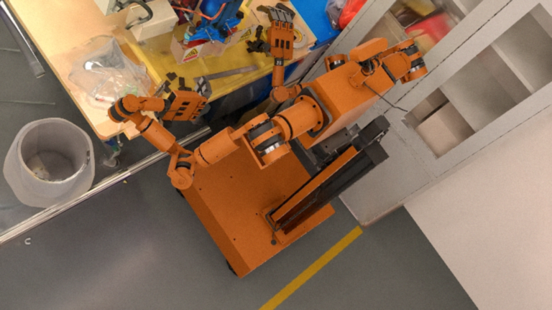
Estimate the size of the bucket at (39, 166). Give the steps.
Physical size ≈ 42.1 cm
Edges: (48, 117), (48, 208)
Apparent size = 208 - 117 = 91 px
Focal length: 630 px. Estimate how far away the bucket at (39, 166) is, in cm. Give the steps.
Distance from the camera = focal length · physical size / apparent size = 630 · 42.1 / 91 = 291.5 cm
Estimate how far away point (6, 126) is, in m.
3.08
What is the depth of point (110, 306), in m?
2.92
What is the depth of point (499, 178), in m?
3.21
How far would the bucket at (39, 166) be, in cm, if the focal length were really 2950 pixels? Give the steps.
Distance from the camera = focal length · physical size / apparent size = 2950 · 42.1 / 91 = 1364.8 cm
